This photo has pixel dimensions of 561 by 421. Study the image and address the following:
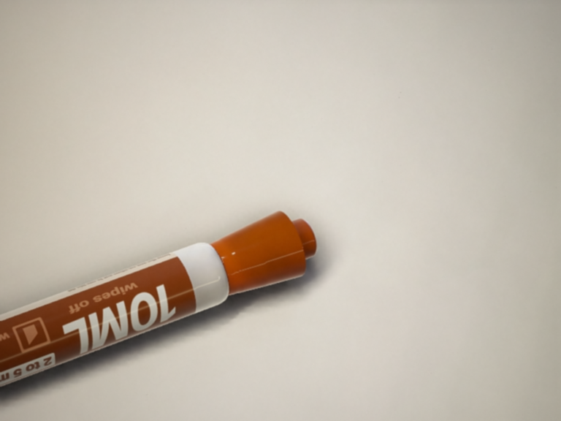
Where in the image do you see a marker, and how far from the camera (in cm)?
[111, 307], 56.4 cm

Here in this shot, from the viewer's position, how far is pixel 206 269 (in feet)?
1.881

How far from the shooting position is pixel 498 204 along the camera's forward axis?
61.8cm

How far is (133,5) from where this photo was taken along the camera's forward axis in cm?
62.8

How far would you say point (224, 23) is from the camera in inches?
24.82

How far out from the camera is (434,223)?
611 millimetres

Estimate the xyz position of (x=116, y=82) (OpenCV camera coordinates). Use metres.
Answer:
(-0.046, -0.036, 0.615)

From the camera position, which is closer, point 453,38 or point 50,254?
point 50,254

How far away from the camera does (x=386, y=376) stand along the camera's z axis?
23.13 inches

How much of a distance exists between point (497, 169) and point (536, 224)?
0.065 feet

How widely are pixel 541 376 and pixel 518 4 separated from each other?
12.0cm

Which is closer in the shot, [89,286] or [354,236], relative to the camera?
[89,286]

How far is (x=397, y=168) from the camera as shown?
0.618 m

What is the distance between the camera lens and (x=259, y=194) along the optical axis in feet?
1.990

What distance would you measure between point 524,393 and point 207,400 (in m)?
0.087

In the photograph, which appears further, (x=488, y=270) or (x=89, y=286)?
(x=488, y=270)

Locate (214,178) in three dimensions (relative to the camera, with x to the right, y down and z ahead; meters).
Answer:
(-0.018, -0.009, 0.606)

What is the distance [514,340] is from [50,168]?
13.6 cm
